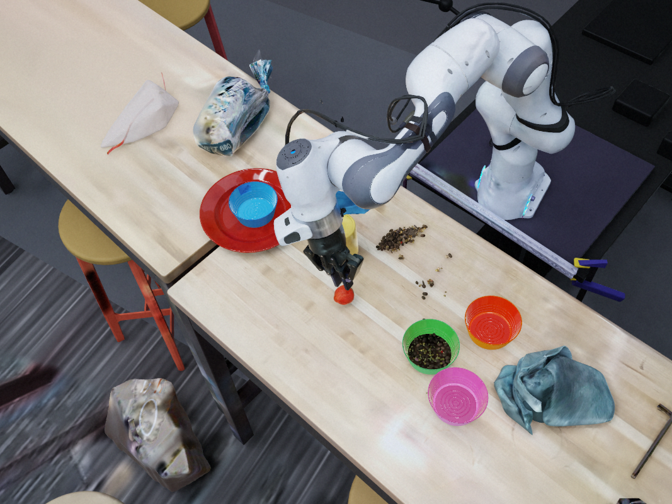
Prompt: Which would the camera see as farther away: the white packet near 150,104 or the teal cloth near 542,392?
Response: The white packet, I'd say.

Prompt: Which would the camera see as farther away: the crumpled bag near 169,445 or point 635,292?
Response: Point 635,292, I'd say.

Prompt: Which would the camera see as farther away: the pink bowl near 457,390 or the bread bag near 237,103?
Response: The bread bag, I'd say.

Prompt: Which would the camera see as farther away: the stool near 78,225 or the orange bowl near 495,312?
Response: The stool, I'd say.

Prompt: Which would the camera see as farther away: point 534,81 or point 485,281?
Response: Point 485,281, I'd say.

